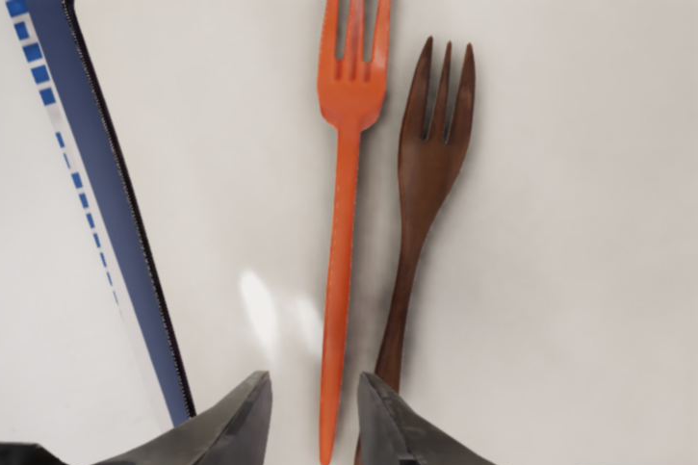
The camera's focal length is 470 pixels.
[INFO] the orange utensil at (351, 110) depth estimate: 0.161m
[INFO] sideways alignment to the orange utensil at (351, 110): 0.010m to the right
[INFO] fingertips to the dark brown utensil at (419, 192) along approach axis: 0.055m
